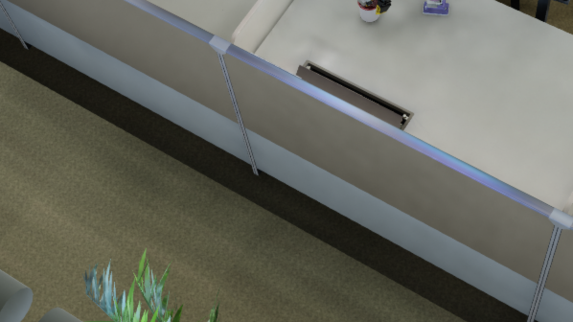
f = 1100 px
Prompt: From where the camera is, is the spot at pixel [560, 126] the more distant one compared to the spot at pixel [355, 271]?
Response: no

Prompt: What's the distance from my viewpoint to the spot at pixel [287, 195]?
Response: 505 centimeters

Prompt: Distance of the spot at pixel [191, 43] from camera < 860 centimeters?
Response: yes

Prompt: Looking at this photo, what's the depth of the spot at pixel [92, 146]?
Response: 528 centimeters

Prompt: Report the depth value at the spot at pixel [422, 216].
Response: 435 centimeters

